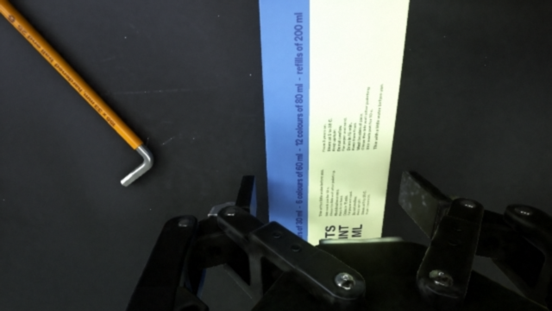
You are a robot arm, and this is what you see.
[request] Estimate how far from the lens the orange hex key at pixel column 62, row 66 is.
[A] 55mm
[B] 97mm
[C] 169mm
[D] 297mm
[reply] [C]
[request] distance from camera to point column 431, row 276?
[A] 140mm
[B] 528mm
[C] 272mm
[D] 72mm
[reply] [D]
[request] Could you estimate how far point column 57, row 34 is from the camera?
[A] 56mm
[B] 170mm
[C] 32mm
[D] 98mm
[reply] [B]
